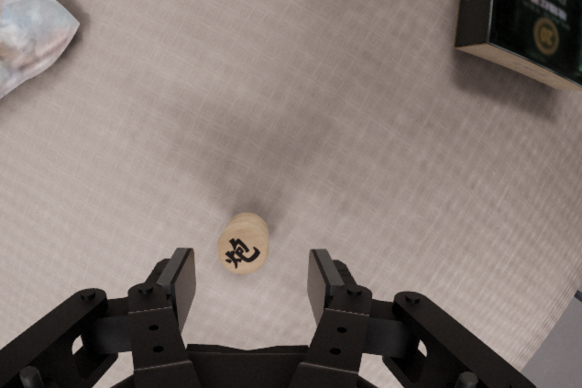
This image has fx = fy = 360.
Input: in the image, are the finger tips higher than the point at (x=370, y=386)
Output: Yes.
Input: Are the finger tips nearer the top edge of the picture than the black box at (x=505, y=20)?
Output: No.
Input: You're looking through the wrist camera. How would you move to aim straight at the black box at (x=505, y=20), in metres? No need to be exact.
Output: Move 0.13 metres right and 0.12 metres up to align with the black box at (x=505, y=20).
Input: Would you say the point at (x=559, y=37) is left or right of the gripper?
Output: Confirmed: right.
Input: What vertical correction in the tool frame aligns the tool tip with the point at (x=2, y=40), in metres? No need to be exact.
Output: The point at (x=2, y=40) is 0.12 metres up.
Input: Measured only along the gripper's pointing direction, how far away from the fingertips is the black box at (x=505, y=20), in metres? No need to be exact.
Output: Around 0.02 metres to go.
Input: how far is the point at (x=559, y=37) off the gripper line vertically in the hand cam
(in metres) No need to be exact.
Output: 0.13 metres up.
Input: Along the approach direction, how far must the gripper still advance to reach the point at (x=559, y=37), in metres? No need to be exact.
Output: Around 0.02 metres to go.
